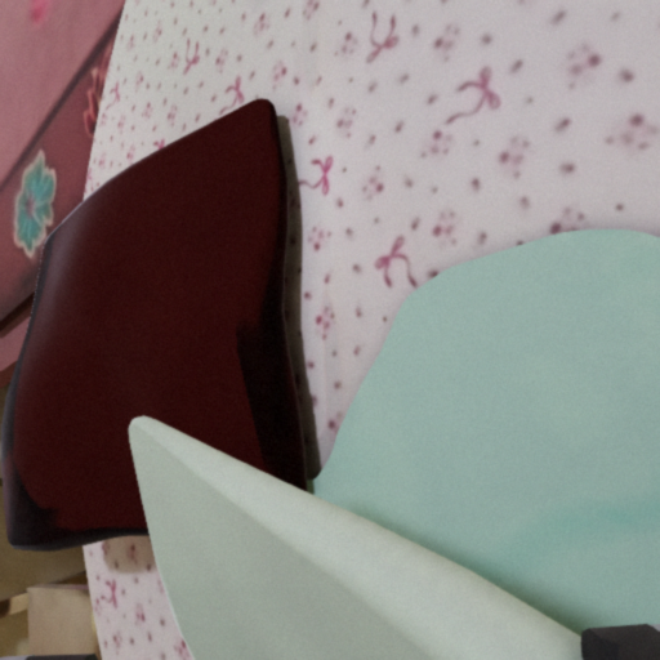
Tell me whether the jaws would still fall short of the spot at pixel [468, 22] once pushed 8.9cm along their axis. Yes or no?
yes
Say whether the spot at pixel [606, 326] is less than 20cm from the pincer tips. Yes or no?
yes
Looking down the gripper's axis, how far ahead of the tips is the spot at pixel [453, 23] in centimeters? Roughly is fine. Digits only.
14
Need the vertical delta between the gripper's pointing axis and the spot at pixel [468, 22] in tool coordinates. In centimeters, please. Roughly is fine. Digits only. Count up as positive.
23
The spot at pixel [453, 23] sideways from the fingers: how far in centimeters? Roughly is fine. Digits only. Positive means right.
6
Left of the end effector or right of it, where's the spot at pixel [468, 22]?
right
